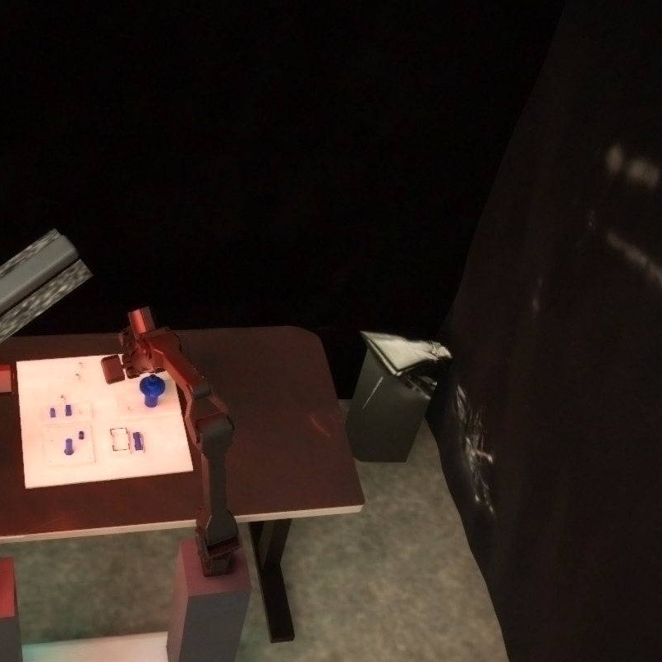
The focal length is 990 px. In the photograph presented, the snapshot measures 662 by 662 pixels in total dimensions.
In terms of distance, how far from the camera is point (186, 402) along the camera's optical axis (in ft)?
8.096

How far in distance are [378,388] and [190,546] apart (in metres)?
1.110

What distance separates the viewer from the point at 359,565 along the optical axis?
3.116 meters

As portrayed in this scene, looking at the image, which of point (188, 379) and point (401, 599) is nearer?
point (188, 379)

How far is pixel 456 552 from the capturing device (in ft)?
10.556

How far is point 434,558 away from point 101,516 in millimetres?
1343

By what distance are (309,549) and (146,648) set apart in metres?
0.720

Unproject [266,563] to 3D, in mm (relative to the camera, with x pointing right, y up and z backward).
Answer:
(-195, -705, -2972)

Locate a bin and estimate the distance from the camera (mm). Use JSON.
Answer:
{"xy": [384, 439], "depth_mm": 3323}

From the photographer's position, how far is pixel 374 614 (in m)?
3.005

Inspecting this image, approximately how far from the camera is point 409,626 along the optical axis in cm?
300.0

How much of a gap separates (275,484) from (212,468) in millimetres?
382

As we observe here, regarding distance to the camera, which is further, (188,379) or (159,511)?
(159,511)

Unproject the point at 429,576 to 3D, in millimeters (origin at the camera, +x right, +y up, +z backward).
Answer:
(311, -779, -3136)

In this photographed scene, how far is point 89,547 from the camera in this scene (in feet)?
9.787

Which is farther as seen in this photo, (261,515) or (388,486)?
(388,486)

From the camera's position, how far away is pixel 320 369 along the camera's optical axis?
103.59 inches

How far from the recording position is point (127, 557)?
298.4 cm
